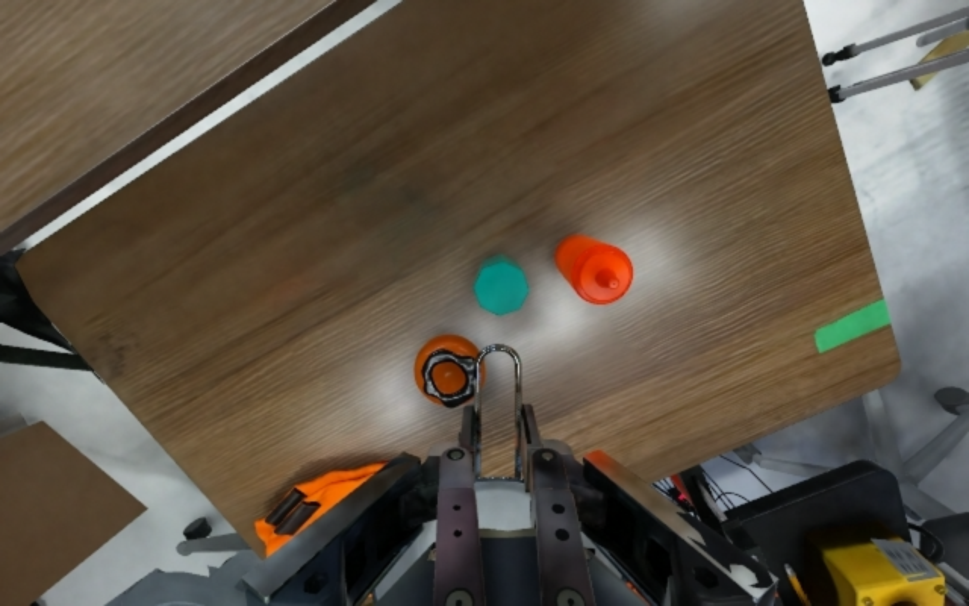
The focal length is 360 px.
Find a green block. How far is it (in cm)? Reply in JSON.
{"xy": [501, 288], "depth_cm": 25.8}
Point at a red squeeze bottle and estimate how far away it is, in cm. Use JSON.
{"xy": [610, 279], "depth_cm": 18.4}
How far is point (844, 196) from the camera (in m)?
0.28
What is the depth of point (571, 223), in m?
0.29
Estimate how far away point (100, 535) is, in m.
1.08
